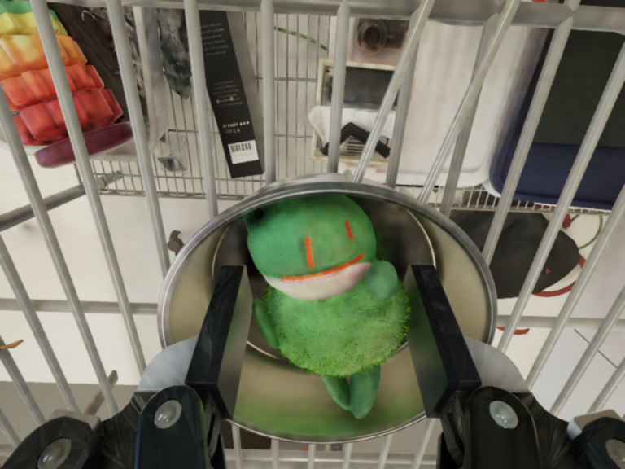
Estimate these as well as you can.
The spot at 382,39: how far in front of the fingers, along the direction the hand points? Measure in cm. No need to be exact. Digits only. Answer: 43
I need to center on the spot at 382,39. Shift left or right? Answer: right
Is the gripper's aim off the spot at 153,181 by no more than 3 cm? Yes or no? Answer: No
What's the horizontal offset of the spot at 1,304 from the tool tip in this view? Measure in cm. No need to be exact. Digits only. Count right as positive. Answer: -13
